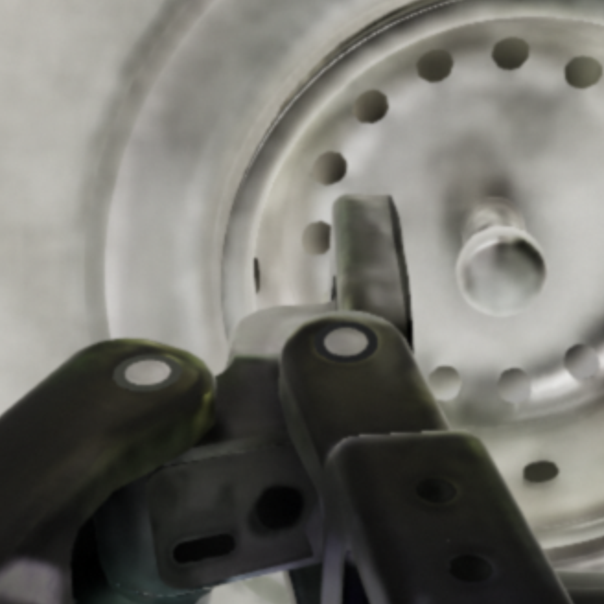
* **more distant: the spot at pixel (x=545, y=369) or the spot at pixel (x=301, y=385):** The spot at pixel (x=545, y=369).
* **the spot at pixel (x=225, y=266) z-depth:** 18.1 centimetres.
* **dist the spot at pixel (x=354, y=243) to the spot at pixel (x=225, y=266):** 3.3 centimetres.
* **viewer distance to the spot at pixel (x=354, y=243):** 15.2 centimetres.
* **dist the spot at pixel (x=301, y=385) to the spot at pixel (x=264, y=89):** 6.1 centimetres.
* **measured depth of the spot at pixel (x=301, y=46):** 16.8 centimetres.
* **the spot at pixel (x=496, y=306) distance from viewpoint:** 18.9 centimetres.
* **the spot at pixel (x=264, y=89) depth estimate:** 17.1 centimetres.
